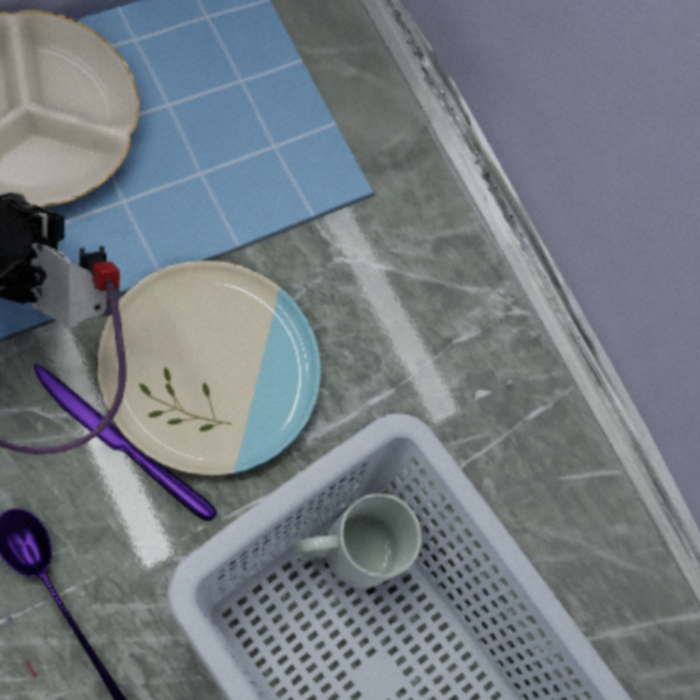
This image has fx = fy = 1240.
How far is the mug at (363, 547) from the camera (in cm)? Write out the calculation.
True size ≈ 6.4 cm
Endpoints: (341, 515), (386, 579)
Size in pixels = √((386 - 341)² + (579 - 515)²) = 78 px
Distance = focal length × true size / size in pixels = 1240 × 6.4 / 78 = 101.7 cm
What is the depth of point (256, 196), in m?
1.24
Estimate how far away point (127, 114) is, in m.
1.23
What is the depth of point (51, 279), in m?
1.03
